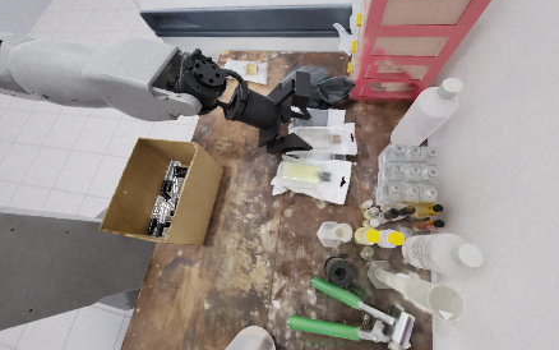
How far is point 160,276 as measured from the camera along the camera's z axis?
0.43 m

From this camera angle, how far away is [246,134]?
19.96 inches

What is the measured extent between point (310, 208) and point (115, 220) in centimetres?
36.3

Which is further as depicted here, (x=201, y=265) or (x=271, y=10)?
(x=271, y=10)

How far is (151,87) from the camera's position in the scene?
28.4cm

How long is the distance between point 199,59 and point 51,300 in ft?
1.73

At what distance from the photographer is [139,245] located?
1.905 ft

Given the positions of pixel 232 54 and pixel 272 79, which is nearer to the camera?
pixel 272 79

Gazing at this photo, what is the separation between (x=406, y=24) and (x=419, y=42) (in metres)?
0.05

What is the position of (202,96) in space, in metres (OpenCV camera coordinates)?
(-0.106, -0.108, 0.286)

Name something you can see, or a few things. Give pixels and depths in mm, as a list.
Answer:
- white plastic bottle (409, 129): 365 mm
- brown cardboard box (139, 182): 415 mm
- measuring cylinder (451, 299): 190 mm
- bagged yellow bottle (328, 180): 394 mm

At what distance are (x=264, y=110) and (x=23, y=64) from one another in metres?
0.37

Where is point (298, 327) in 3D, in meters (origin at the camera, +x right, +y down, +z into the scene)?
(0.033, 0.260, 0.346)

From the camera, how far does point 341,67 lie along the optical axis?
0.52 metres

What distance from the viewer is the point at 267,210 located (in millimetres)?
440

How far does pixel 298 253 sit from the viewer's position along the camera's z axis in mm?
402

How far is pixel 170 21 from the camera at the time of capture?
1.858 ft
